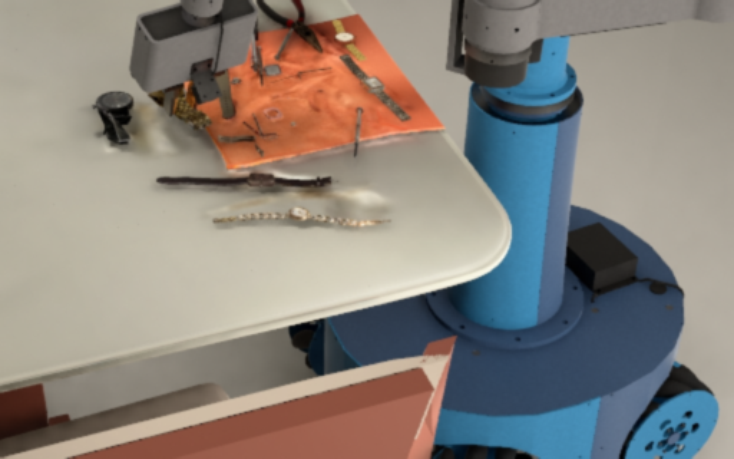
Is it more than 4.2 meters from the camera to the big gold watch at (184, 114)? No.
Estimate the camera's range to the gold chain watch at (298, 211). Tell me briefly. The gold chain watch at (298, 211) sits about 1.58 meters away.
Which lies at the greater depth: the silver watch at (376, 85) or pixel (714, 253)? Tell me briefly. Pixel (714, 253) is more distant.
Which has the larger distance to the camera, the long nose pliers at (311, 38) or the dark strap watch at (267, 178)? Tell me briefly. That would be the long nose pliers.
